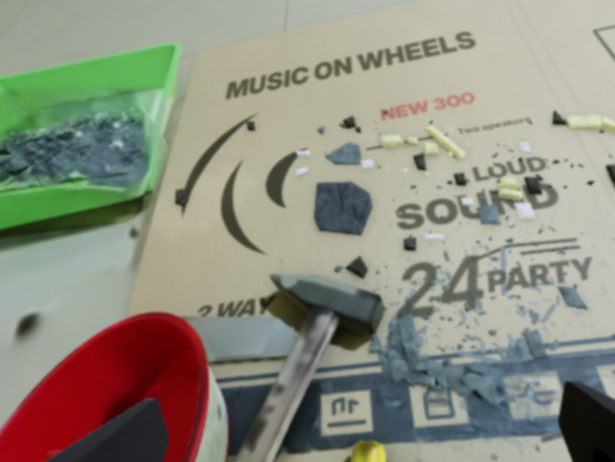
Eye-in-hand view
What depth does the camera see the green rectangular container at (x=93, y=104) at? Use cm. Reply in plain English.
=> It's about 84.9 cm away.
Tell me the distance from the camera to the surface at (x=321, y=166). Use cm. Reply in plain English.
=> Maybe 56.4 cm.
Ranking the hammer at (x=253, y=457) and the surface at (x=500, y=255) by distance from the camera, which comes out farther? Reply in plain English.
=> The surface at (x=500, y=255) is the farther one.
